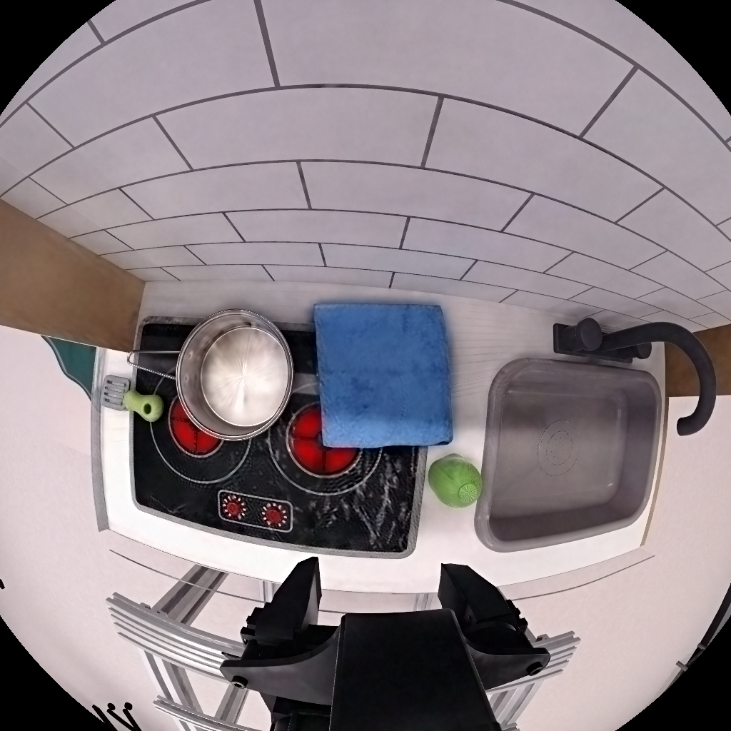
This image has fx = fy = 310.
the silver metal pot at (229, 380)/point (597, 193) farther from lens: silver metal pot at (229, 380)
the spatula at (143, 405) z-depth (metres): 0.218
spatial distance the spatula at (143, 405) to the silver metal pot at (229, 380) (metres): 0.089
the blue cloth at (391, 346) depth value (metres): 0.232
point (154, 417) vs point (307, 166) depth delta (metres): 0.115
depth of point (219, 298) (metres): 0.244
